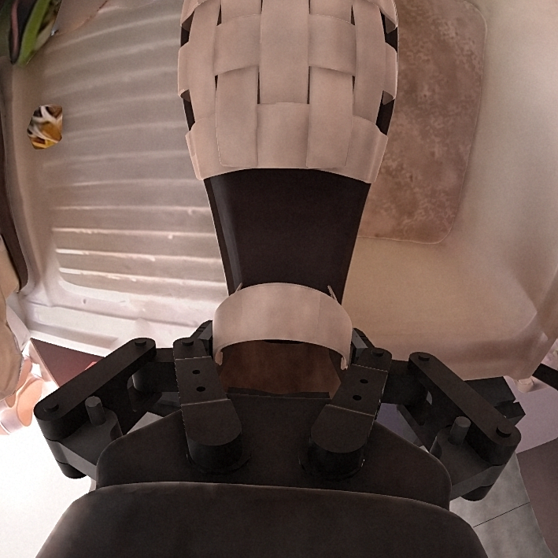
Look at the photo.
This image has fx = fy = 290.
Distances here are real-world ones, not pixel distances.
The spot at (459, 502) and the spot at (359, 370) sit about thirty-seven centimetres from each other.
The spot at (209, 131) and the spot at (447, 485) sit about twelve centimetres from each other.
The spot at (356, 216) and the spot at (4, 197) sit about thirty centimetres from each other.
